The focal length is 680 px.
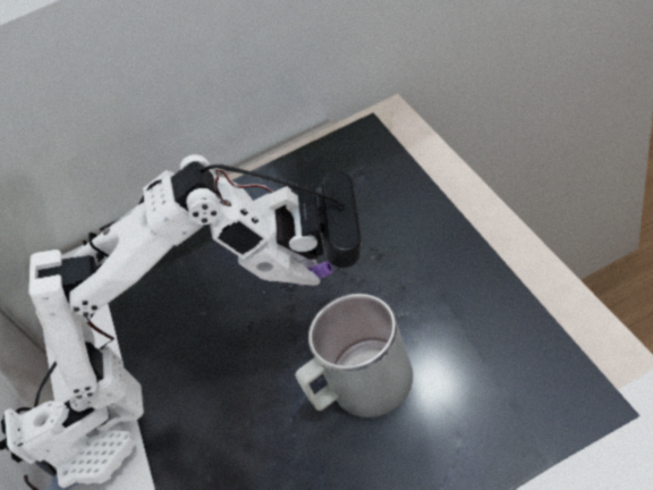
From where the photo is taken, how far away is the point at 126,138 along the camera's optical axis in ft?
3.080

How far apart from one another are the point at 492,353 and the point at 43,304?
0.438 meters

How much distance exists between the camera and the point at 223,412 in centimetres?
75.9

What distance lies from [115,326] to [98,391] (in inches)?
8.99

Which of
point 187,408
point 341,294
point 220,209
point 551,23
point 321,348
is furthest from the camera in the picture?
point 551,23

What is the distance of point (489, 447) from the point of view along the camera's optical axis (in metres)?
0.649

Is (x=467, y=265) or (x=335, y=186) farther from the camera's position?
(x=467, y=265)

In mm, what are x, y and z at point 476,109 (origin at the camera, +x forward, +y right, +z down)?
(1147, 256, -231)

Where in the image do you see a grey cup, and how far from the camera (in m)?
[355,378], 0.647 m

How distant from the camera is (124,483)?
0.734 m

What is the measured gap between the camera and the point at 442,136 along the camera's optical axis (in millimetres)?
1156

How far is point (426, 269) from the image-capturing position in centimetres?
81.5

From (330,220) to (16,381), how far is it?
0.614m

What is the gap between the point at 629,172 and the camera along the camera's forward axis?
142.8 centimetres

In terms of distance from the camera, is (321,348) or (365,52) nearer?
(321,348)

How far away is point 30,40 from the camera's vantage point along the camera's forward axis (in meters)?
0.815

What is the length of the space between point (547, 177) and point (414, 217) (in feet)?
1.858

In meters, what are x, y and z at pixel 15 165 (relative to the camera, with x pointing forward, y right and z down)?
(0.903, -0.401, -0.103)
